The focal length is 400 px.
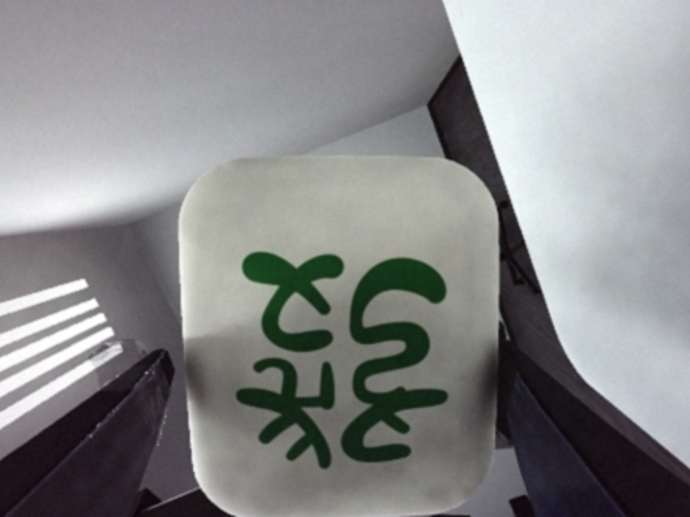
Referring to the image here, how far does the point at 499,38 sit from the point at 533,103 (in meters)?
0.061

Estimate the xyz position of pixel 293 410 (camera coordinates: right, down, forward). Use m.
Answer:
(-0.012, 0.037, 0.099)

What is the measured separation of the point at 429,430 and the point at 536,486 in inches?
1.06

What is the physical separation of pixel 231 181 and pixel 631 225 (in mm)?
225

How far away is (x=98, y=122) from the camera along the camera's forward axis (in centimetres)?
139.4

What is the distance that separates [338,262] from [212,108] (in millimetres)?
1719

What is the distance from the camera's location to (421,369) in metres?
0.096

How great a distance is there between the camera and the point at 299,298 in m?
0.097

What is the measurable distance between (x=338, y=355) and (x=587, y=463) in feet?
0.182

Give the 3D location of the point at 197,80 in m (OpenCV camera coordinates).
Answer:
(-0.456, -0.564, 1.332)

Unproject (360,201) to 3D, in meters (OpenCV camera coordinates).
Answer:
(0.004, -0.014, 0.097)

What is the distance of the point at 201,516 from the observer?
13.29 inches

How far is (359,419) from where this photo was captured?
0.322 feet

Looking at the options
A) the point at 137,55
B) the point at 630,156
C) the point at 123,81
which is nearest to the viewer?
the point at 630,156

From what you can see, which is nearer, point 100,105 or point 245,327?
point 245,327

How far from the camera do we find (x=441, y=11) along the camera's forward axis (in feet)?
4.804

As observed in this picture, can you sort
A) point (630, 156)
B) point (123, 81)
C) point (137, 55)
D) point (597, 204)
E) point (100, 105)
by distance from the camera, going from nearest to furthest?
point (630, 156)
point (597, 204)
point (137, 55)
point (123, 81)
point (100, 105)

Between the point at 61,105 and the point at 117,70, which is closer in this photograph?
the point at 117,70

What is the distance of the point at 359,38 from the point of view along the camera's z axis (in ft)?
4.737

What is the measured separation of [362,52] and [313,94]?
39.3 centimetres

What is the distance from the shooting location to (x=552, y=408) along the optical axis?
0.077 metres

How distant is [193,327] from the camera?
0.105 meters

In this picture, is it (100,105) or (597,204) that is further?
(100,105)
